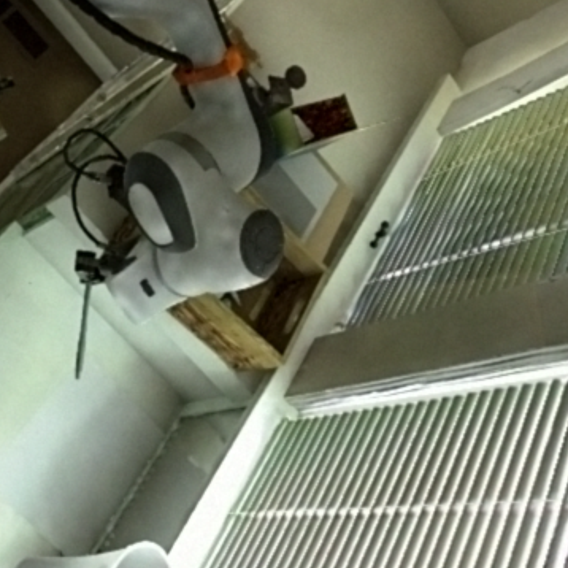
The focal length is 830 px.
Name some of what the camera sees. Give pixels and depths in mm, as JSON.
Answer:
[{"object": "brown rectangular box", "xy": [333, 216], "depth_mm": 1513}]

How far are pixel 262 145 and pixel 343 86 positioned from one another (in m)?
0.861

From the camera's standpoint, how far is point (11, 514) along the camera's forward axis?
1.248 m

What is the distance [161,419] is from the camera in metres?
1.476

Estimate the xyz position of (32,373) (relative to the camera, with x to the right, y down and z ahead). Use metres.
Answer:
(-0.408, 0.146, 1.325)

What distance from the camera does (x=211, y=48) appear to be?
2.775 ft

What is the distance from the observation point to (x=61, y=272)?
4.574 ft

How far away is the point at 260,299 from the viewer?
1396 mm

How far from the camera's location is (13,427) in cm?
128.2

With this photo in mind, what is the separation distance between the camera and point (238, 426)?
124.4cm

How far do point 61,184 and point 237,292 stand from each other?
1.325 ft

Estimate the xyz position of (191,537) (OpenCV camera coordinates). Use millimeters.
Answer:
(-128, 348, 1125)

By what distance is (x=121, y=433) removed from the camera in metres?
1.411

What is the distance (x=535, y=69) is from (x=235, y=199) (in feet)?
3.360

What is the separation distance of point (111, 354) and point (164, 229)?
647 mm
